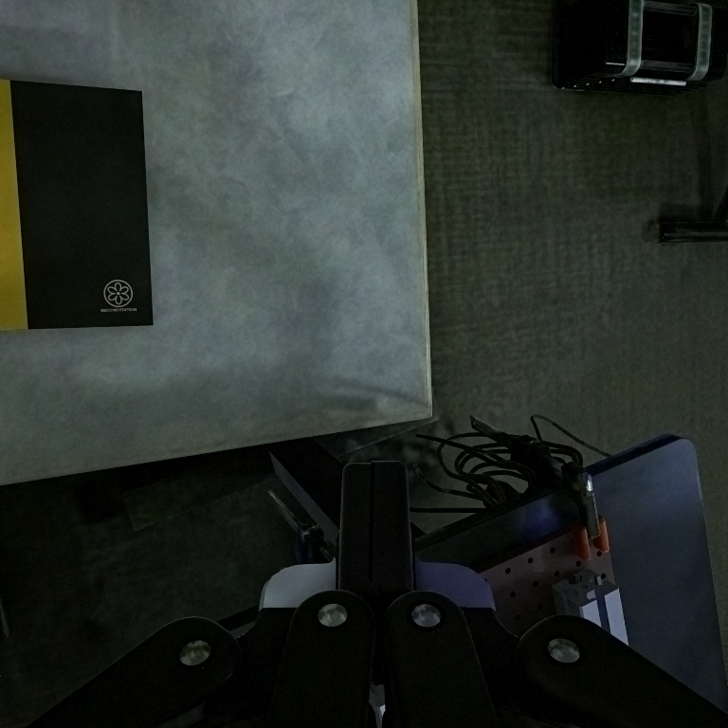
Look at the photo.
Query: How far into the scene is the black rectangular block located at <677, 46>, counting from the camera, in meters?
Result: 1.39 metres
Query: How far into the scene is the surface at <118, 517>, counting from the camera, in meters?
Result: 1.25 metres
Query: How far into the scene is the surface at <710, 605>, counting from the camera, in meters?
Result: 0.76 metres
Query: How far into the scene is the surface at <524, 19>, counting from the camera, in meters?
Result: 1.39 metres
